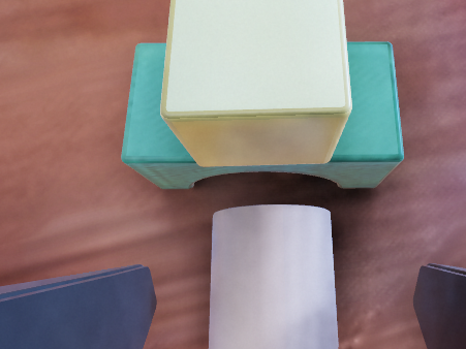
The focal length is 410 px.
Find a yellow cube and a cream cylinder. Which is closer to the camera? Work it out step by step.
Yellow cube: pixel (234, 104), depth ≈ 6.1 cm
Cream cylinder: pixel (249, 270), depth ≈ 8.3 cm
Depths: 6.1 < 8.3
Answer: yellow cube
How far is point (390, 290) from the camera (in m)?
0.11
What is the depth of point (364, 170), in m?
0.10
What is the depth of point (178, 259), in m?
0.11
